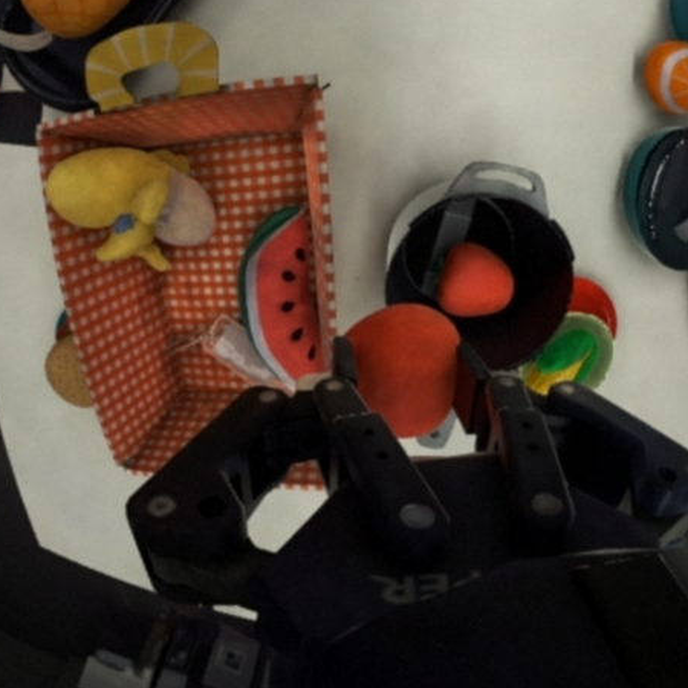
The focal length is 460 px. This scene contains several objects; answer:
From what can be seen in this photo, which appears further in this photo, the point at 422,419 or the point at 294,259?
the point at 294,259

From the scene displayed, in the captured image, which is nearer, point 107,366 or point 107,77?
point 107,77

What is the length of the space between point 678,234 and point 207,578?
359 mm

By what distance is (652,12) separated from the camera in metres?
0.227

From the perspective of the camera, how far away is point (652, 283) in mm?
327

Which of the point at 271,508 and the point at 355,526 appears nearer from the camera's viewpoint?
the point at 355,526

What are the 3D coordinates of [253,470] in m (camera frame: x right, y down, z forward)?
(-0.026, 0.036, 0.126)

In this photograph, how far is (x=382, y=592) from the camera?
67 millimetres

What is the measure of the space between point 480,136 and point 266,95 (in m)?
0.160

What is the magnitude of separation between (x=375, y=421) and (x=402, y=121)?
0.256 metres

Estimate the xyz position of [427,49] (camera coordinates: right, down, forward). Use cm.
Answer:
(6.0, -20.1, 26.4)

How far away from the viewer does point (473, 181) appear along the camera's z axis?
0.755 feet

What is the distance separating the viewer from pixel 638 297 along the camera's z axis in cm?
33.3

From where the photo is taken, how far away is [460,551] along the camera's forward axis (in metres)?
0.075

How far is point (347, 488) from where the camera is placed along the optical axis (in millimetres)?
95

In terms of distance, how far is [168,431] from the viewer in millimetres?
353

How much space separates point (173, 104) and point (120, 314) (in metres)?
0.163
